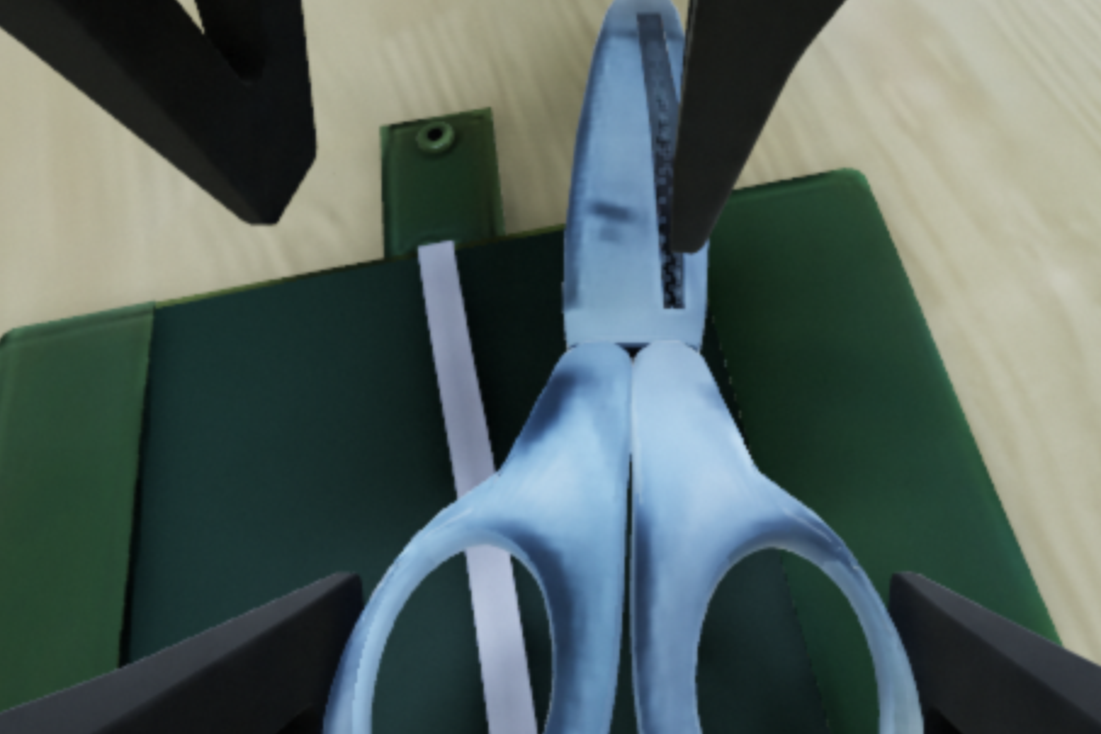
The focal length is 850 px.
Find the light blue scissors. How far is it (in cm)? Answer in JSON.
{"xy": [540, 489], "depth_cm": 9.8}
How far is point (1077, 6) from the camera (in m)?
0.271
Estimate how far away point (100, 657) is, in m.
0.171
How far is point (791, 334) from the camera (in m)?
0.209
